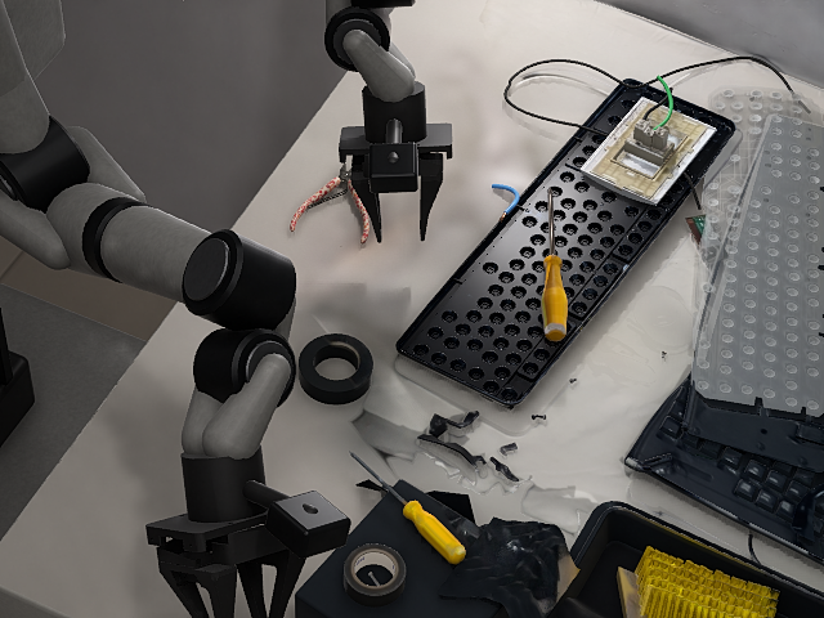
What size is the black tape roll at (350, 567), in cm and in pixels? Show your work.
Real size ≈ 5.2 cm
Edges: (374, 543), (374, 607)
Size in the image = 607 − 543 = 64 px
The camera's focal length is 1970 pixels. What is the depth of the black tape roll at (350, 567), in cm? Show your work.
Distance from the camera = focal length × real size / size in the image = 1970 × 5.2 / 64 = 160.1 cm
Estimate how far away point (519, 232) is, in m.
1.869
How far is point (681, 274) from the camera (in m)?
1.858
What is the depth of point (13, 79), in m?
1.521
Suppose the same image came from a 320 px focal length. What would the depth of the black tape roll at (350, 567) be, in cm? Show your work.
Distance from the camera = focal length × real size / size in the image = 320 × 5.2 / 64 = 26.0 cm
